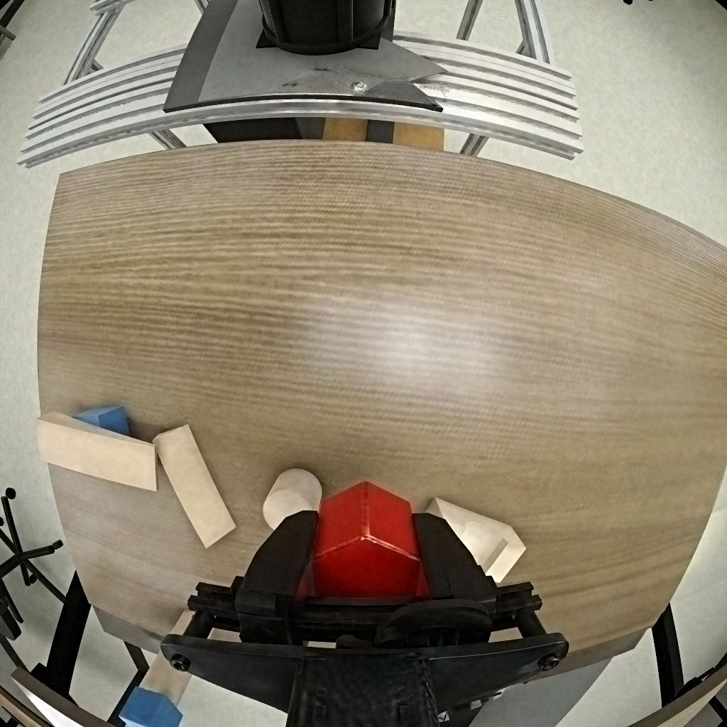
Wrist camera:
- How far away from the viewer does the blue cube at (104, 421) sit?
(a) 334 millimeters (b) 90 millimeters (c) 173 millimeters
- c
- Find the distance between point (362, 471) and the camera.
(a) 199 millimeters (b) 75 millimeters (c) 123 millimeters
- a
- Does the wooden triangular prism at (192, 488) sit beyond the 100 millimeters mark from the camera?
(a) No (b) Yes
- b
